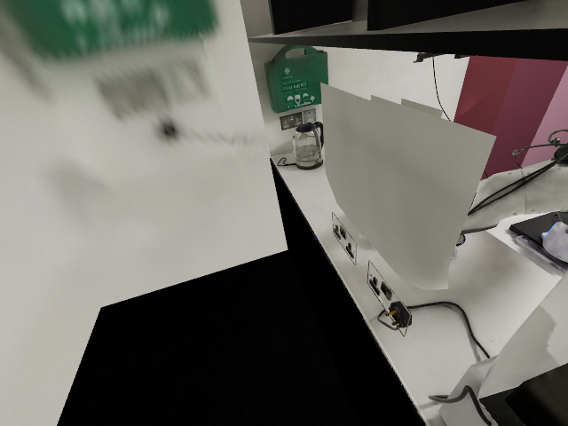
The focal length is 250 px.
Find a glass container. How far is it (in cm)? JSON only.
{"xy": [309, 138], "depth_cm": 137.8}
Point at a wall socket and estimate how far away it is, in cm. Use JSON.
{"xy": [374, 285], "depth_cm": 58.4}
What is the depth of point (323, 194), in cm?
125.7
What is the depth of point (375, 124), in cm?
40.0
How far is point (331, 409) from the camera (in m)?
1.288
